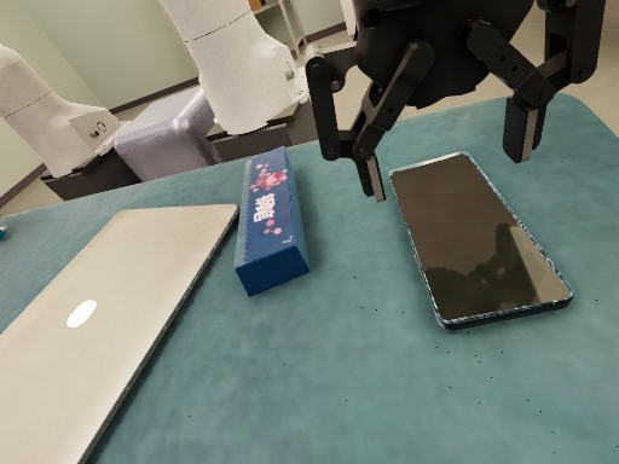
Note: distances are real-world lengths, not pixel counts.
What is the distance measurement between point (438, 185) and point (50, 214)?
0.655 m

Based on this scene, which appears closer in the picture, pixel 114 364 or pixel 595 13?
pixel 595 13

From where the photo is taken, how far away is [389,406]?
17.5 centimetres

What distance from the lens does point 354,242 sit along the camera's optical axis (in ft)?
0.881

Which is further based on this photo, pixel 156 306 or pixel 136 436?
pixel 156 306

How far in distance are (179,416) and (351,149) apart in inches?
8.28

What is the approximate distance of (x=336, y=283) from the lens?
9.65 inches

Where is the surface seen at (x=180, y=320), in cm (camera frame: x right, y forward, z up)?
(-11.2, 27.5, -7.7)

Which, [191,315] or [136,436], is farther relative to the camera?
[191,315]

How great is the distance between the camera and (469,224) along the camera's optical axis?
229 millimetres

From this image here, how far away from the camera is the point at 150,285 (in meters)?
0.304

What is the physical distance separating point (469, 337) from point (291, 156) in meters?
0.301

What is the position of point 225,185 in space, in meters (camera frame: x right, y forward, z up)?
(-0.111, 0.419, 0.062)

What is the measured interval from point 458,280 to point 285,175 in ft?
0.601

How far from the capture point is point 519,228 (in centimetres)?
21.2

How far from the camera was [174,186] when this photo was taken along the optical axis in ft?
1.545

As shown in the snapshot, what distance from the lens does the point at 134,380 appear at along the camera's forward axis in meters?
0.240
